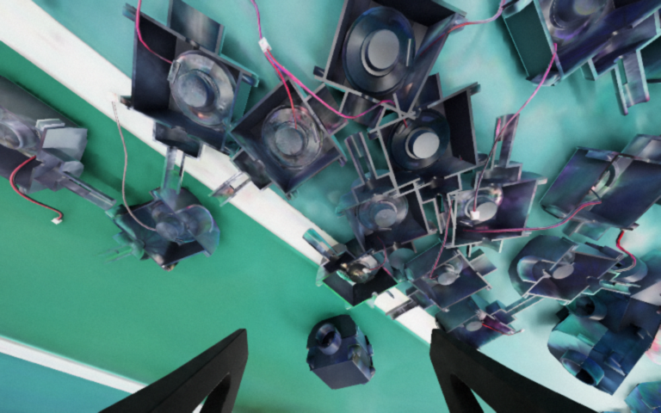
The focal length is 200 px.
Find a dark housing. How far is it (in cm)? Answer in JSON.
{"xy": [188, 48], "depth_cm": 13.9}
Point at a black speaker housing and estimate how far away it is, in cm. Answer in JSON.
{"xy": [34, 126], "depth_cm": 13.7}
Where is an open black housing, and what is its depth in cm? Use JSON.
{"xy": [270, 143], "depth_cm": 15.8}
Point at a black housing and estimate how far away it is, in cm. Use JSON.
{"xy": [156, 221], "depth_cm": 19.3}
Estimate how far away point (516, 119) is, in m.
0.132
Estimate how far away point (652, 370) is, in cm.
33.6
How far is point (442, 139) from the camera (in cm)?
15.6
